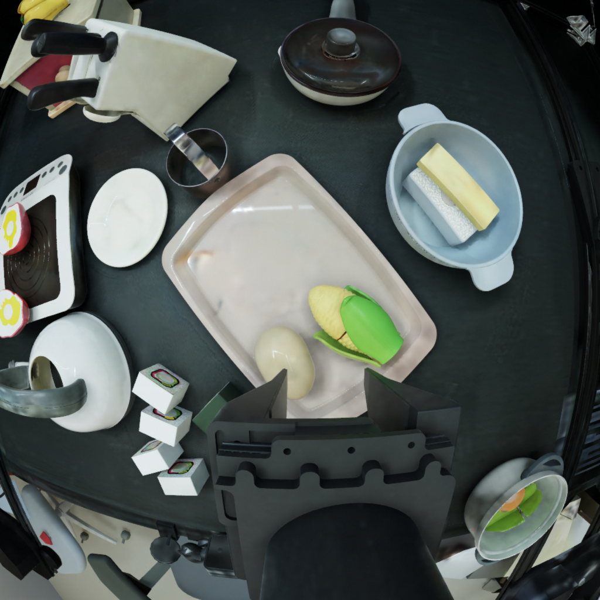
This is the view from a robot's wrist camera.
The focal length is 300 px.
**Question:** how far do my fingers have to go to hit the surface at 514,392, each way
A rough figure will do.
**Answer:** Move 20 cm right, 5 cm down and 6 cm forward.

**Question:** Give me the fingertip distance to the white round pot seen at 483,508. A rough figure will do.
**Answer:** Distance is 23 cm.

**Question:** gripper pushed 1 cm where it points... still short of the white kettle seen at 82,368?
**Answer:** yes

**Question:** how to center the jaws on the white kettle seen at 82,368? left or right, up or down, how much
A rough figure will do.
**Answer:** Move 20 cm left and 1 cm down to align with the white kettle seen at 82,368.

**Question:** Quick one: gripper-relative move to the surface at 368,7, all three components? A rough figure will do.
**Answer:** The fingertips need to go 7 cm right, 41 cm up and 6 cm forward.

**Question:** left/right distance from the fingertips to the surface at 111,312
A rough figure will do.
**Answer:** Around 21 cm left.

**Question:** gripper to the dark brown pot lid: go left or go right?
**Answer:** Going by the photo, right.

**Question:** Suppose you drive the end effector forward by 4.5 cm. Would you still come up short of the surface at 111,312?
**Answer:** yes

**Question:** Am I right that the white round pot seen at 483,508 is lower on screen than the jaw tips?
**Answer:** Yes.

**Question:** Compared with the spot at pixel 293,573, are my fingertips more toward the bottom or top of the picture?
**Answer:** The fingertips are nearer the top of the picture than the spot at pixel 293,573.

